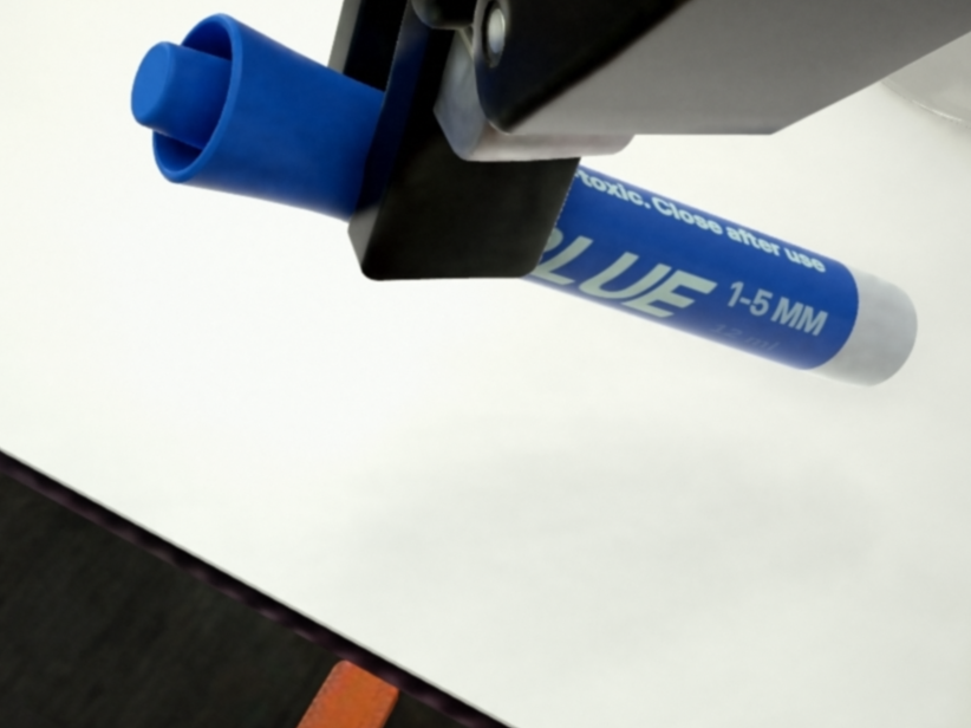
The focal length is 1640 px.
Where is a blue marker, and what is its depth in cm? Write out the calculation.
Position in the image: (756, 274)
Endpoints: (706, 340), (744, 225)
Apparent span = sqrt((744 - 706)**2 + (340 - 225)**2) = 121 px
True span ~ 1.6 cm
Depth = focal length * true span / apparent span = 1640 * 1.6 / 121 = 21.7 cm
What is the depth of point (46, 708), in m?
0.954
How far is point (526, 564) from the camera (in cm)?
25.2
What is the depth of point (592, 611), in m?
0.247
